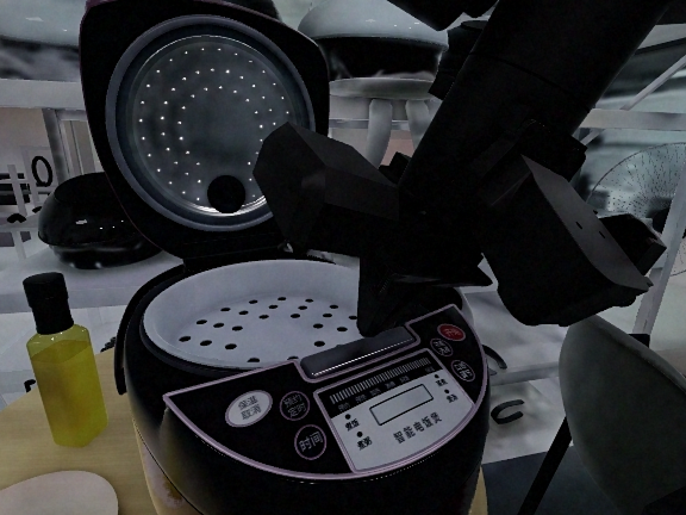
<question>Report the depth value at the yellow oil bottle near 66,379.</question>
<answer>37.8 centimetres</answer>
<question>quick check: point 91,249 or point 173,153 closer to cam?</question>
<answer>point 173,153</answer>
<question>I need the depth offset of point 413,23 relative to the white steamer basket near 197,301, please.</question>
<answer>32.7 centimetres</answer>
